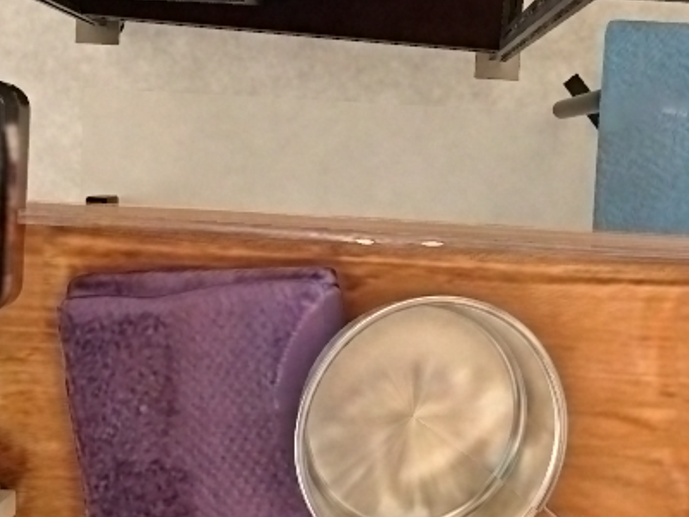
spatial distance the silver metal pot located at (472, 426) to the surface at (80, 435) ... 5.8 inches
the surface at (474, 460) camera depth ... 13.7 inches
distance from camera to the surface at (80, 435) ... 13.7 inches
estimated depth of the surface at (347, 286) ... 13.7 inches
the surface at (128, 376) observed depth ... 13.4 inches
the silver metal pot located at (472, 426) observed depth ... 13.7 inches
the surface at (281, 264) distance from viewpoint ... 13.7 inches
